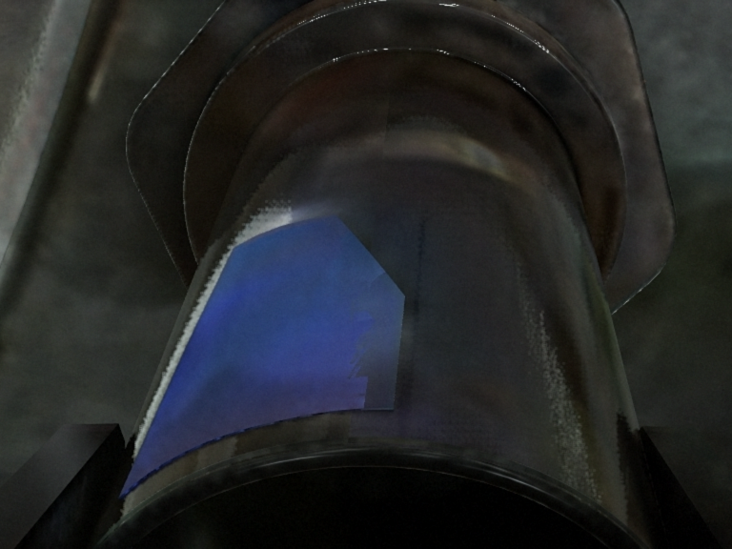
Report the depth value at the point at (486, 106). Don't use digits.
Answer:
Seven inches
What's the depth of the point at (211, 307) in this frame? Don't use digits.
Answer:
Five inches
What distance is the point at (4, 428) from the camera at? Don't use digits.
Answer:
Eleven inches
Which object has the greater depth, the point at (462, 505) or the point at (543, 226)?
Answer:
The point at (462, 505)
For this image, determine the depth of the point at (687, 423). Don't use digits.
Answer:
Ten inches
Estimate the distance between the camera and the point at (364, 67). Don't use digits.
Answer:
Seven inches
